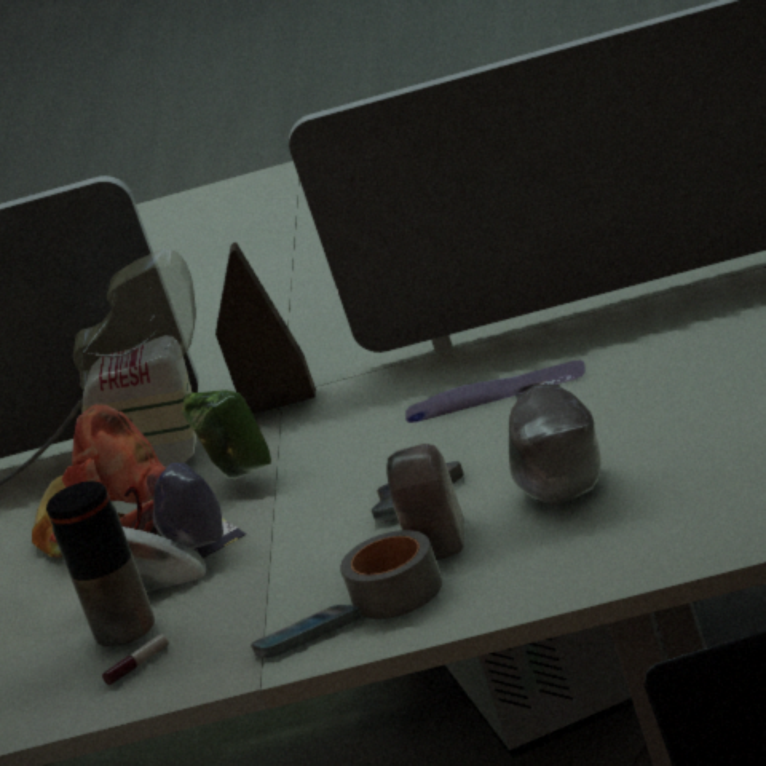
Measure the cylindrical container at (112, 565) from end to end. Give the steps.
Real span ≈ 18.8 cm
Opposite edges: (71, 485), (129, 643)
Span in pixels = √((129 - 71)² + (643 - 485)²) = 168 px
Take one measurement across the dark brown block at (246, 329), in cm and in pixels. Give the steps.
Real span ≈ 8.2 cm
Opposite edges: (217, 340), (281, 317)
Span in pixels = √((281 - 217)² + (340 - 317)²) = 68 px
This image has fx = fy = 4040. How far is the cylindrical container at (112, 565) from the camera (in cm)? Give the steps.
Distance from the camera = focal length · real span / span in pixels = 4040 · 18.8 / 168 = 452.1 cm
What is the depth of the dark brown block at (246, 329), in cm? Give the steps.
Distance from the camera = focal length · real span / span in pixels = 4040 · 8.2 / 68 = 487.2 cm
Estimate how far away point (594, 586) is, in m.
4.282
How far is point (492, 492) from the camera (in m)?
4.540
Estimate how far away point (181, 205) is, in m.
5.566
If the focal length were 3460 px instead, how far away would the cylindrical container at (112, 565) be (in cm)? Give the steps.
Distance from the camera = focal length · real span / span in pixels = 3460 · 18.8 / 168 = 387.2 cm
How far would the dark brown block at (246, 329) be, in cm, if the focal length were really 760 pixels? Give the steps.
Distance from the camera = focal length · real span / span in pixels = 760 · 8.2 / 68 = 91.6 cm
